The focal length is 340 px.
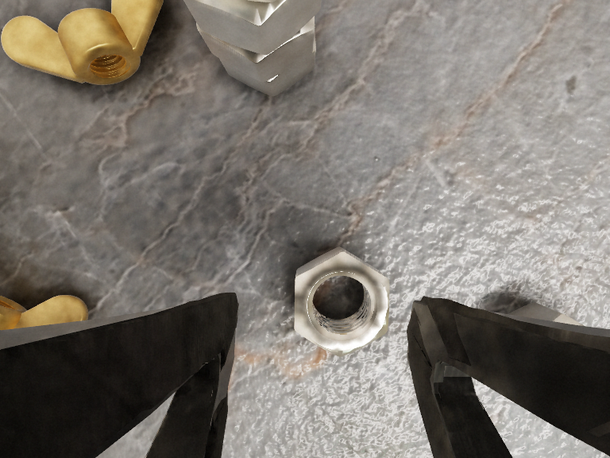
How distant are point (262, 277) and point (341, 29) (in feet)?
0.23

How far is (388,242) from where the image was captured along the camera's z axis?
0.312 feet

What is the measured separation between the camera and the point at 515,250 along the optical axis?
9.5 cm

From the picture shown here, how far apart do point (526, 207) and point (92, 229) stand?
0.12m

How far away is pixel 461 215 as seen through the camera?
0.09 metres

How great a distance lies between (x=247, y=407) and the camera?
3.87 inches

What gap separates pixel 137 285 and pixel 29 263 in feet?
0.10

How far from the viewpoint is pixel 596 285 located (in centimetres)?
9.6

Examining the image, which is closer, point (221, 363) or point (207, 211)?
point (221, 363)

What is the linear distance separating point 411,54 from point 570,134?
4.9 cm

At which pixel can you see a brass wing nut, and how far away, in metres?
[120,41], 0.079 metres

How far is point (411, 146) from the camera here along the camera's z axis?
0.09 m

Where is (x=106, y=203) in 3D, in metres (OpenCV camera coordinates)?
(-0.056, -0.007, 0.094)

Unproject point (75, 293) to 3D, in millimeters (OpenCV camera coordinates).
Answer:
(-66, 19, 96)

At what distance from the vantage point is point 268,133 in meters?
0.09

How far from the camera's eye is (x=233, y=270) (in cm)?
9.6

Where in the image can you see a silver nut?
[358,327]

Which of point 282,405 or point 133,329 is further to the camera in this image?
point 282,405

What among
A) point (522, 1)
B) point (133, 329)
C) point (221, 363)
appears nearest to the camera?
point (133, 329)
